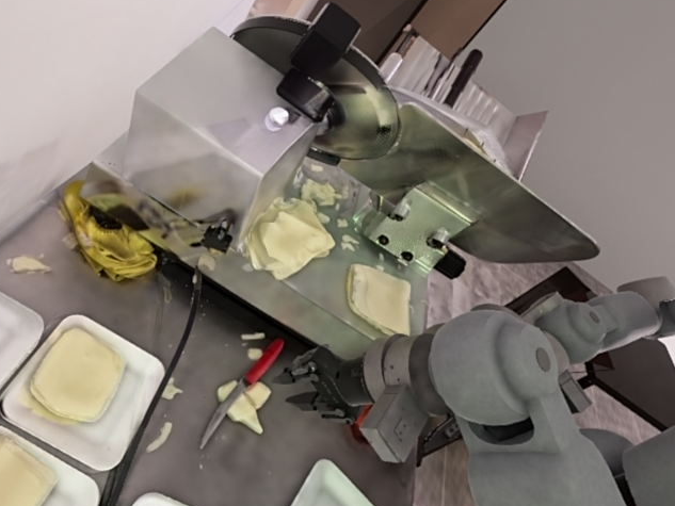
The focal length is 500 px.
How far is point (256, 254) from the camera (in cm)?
69.3
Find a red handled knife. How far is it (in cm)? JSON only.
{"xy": [245, 380], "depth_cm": 69.9}
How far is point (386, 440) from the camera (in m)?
0.424
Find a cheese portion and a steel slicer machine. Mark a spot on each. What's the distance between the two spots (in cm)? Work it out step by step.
Cheese portion: pixel (92, 377), depth ≈ 58.5 cm
Steel slicer machine: pixel (271, 85), depth ≈ 64.3 cm
Gap in the image plane ≈ 41.5 cm
Depth gap = 64.3 - 58.5 = 5.8 cm
Distance = √(gap in the image plane² + depth gap²) = √(41.5² + 5.8²) = 41.9 cm
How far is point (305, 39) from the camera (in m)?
0.574
